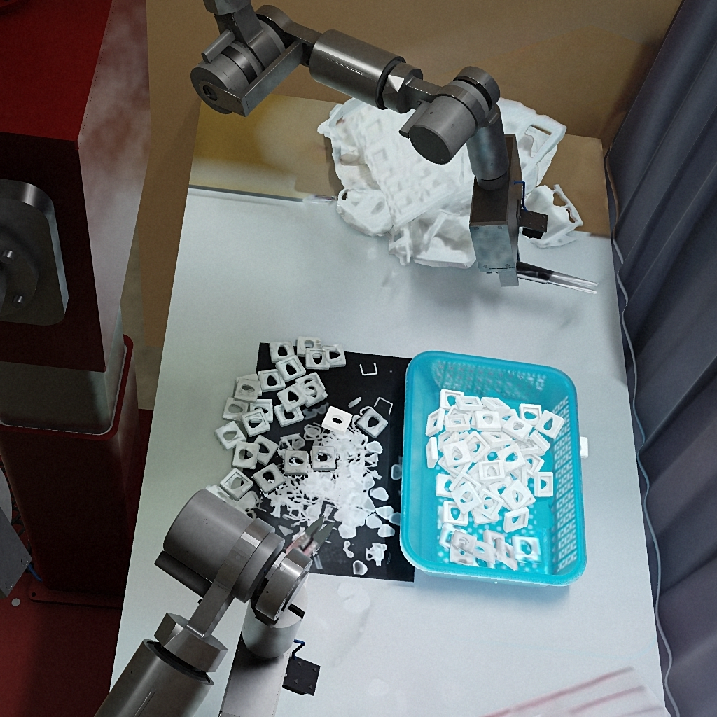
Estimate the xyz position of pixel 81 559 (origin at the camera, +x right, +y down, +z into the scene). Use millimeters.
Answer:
(-383, 277, 1468)

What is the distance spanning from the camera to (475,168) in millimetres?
1200

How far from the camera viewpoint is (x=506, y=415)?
1346 mm

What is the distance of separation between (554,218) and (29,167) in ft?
3.227

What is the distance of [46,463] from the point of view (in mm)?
1211

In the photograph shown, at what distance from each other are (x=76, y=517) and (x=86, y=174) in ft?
2.408

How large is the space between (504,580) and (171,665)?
522 millimetres

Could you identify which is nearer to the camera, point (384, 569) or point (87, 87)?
point (87, 87)

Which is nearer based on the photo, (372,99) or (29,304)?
(29,304)

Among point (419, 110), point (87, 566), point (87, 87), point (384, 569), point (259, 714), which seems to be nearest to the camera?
point (87, 87)

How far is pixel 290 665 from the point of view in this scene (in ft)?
3.091

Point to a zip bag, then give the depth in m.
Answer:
(608, 679), 1.193 m

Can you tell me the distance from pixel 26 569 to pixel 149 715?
101.4 centimetres

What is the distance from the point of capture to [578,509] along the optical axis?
4.027 feet

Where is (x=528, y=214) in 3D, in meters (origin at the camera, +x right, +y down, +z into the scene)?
(0.206, -0.174, 1.286)

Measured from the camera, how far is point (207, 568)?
0.753m

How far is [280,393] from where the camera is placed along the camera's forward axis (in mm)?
1302

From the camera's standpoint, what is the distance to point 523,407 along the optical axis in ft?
4.447
